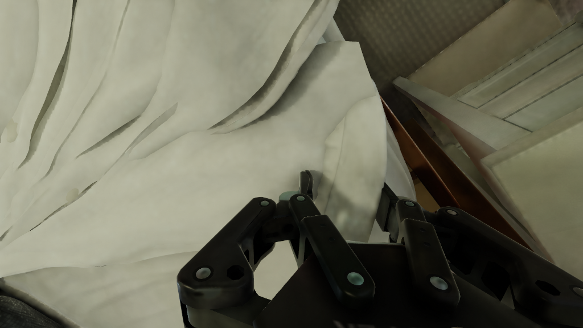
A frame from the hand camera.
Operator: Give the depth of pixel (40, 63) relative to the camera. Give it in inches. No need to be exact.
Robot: about 7 in
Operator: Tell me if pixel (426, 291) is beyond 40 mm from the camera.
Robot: yes
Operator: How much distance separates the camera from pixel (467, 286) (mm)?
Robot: about 81 mm
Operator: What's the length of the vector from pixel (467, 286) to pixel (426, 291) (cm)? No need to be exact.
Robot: about 2 cm
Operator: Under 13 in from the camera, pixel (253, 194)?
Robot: yes
